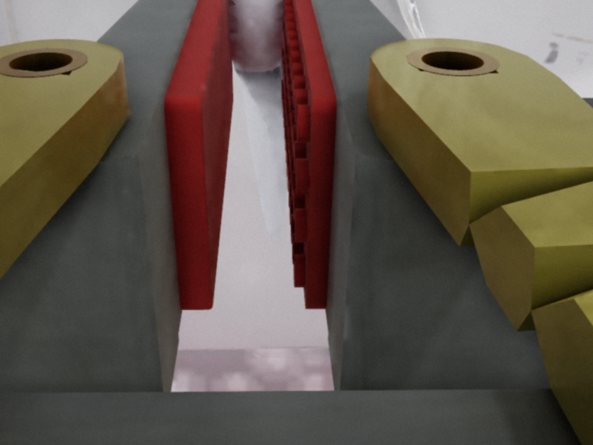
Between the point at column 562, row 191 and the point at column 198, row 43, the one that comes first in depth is the point at column 562, row 191.
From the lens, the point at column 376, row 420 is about 2.5 centimeters away.
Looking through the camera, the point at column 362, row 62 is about 6.0 centimeters away.
